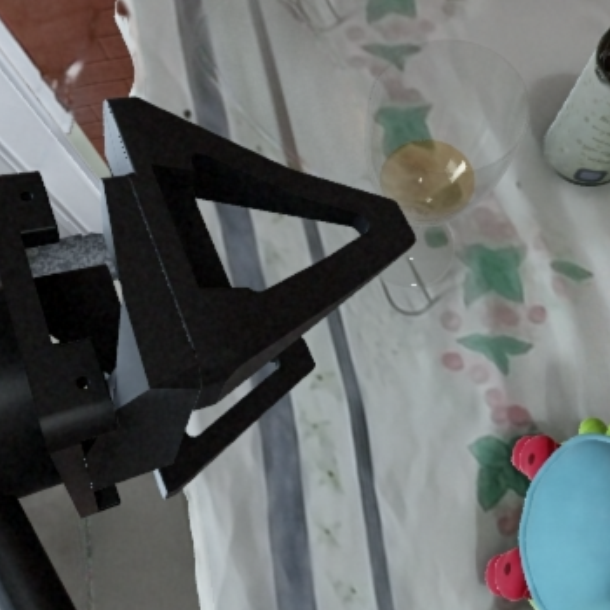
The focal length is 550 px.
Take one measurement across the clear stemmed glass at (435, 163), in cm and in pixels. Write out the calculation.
Real size ≈ 7.7 cm
Endpoints: (366, 163), (510, 163)
Apparent size = 510 − 366 = 144 px
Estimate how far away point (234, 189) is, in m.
0.134
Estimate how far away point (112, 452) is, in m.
0.126
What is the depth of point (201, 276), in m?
0.113
